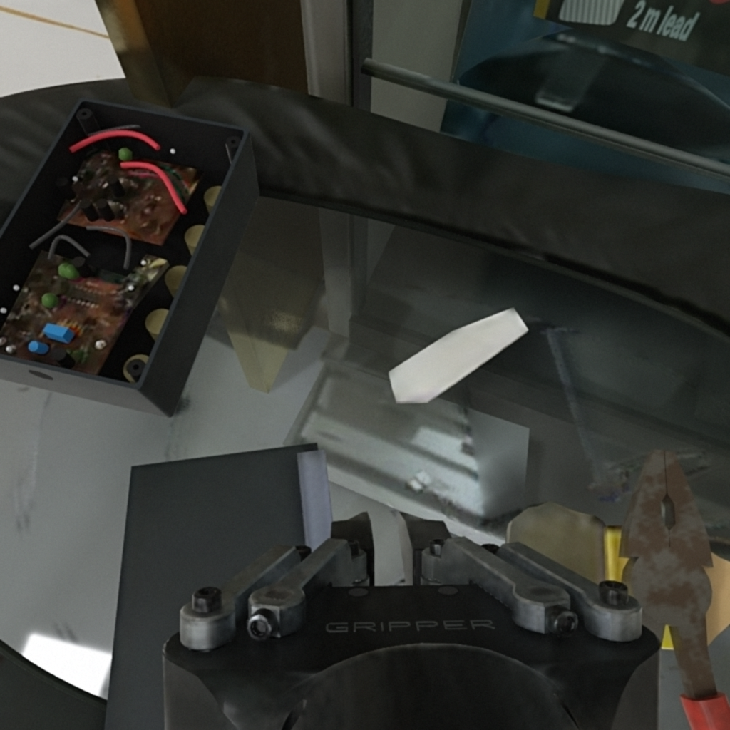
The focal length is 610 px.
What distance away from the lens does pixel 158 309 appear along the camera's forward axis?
31.4 cm

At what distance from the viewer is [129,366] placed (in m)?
0.254

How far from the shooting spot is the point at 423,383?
29.7 cm

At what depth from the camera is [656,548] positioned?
242 millimetres

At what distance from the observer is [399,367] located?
30.0 centimetres

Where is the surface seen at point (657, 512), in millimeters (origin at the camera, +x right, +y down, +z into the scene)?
(118, 59, 247)

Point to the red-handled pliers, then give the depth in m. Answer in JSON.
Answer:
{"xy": [671, 552], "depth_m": 0.242}

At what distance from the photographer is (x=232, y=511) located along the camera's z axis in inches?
10.40

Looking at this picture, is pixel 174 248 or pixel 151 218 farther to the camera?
pixel 174 248

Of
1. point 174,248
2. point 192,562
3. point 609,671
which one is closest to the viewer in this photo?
point 609,671

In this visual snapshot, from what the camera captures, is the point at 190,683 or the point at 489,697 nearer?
the point at 489,697

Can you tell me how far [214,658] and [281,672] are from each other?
0.014 meters

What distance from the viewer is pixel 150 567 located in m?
0.254

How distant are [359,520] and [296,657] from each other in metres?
0.089

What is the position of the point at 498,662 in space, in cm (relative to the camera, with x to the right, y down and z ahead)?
(1.9, 4.2, 8.7)

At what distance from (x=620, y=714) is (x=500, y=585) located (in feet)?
0.108

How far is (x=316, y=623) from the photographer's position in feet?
0.400

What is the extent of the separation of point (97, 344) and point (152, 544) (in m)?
0.091
